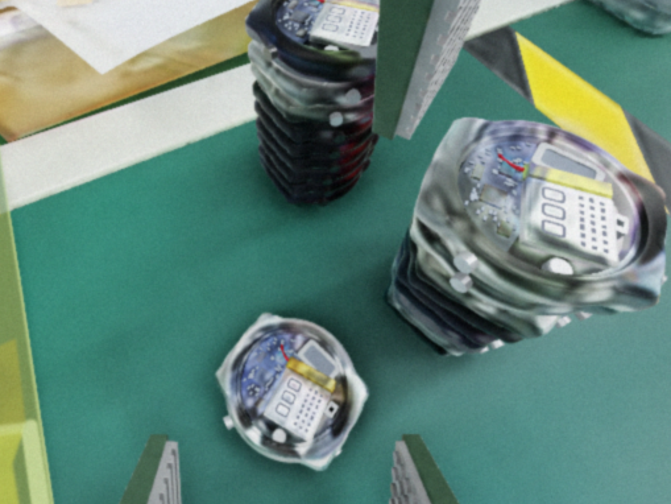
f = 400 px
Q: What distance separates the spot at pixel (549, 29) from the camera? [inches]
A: 10.7
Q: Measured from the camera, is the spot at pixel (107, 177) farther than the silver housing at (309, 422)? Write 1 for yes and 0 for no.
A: 1
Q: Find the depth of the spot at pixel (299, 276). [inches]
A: 6.7
